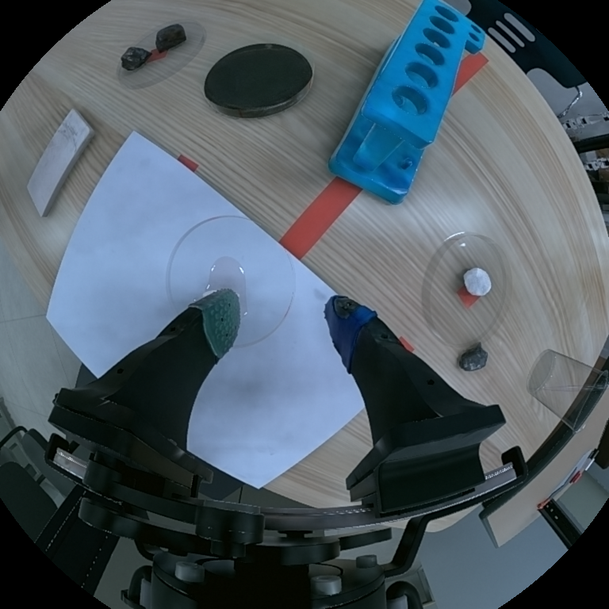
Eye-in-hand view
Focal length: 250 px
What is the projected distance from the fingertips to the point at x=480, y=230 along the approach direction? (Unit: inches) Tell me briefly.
About 2.8 in along the axis.
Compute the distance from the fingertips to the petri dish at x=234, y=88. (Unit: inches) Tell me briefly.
Distance is 6.5 in.
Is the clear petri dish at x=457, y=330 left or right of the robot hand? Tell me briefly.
Going by the photo, right.
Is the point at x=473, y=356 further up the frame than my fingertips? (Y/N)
N.
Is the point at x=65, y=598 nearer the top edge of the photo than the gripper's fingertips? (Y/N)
N.
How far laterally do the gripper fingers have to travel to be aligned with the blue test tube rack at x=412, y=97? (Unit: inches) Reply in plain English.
Roughly 2.5 in right for the blue test tube rack at x=412, y=97.
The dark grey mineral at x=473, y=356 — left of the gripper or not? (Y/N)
N.
